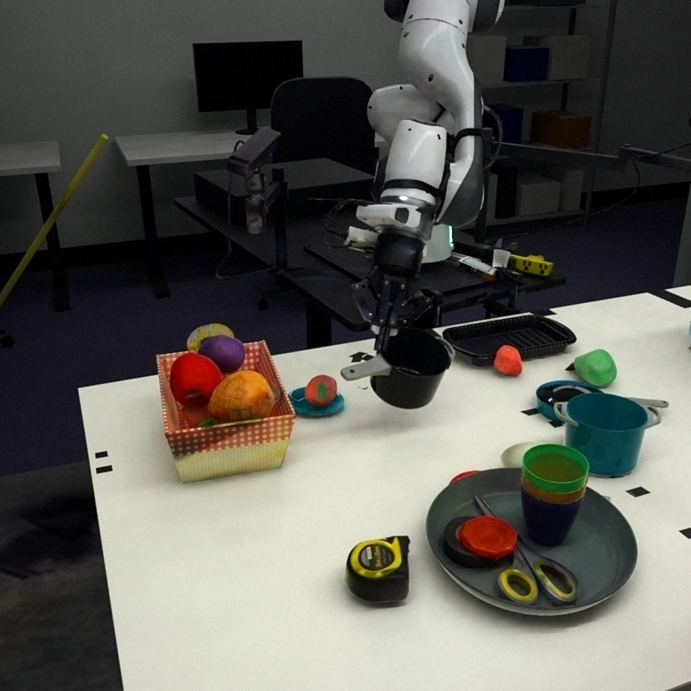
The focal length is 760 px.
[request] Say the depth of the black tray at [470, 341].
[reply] 153.1 centimetres
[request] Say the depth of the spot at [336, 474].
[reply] 111.1 centimetres
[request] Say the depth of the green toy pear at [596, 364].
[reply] 132.3 centimetres
